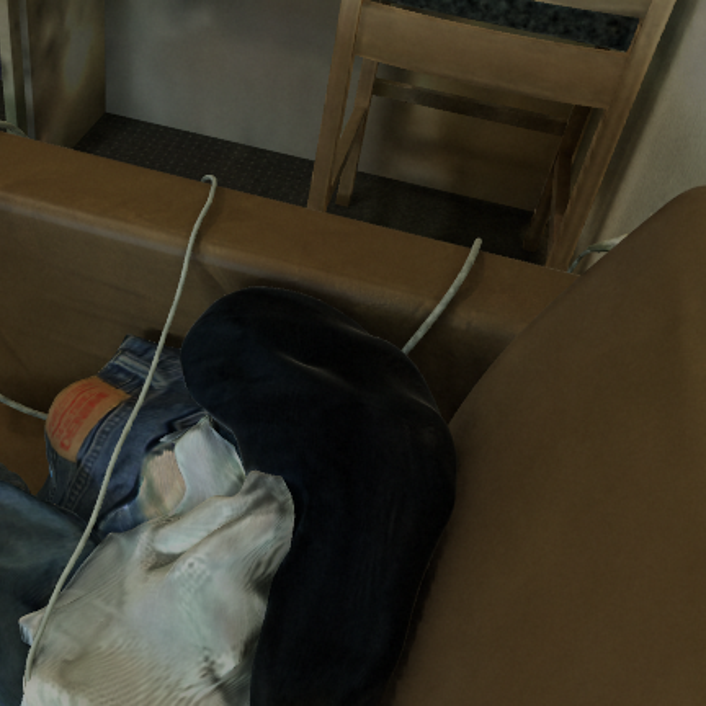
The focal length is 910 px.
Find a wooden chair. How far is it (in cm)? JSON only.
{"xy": [520, 66], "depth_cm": 138.0}
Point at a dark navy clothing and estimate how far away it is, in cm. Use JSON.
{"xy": [345, 404], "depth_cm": 62.6}
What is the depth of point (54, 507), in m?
0.700
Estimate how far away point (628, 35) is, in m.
1.350
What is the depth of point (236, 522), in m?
0.613
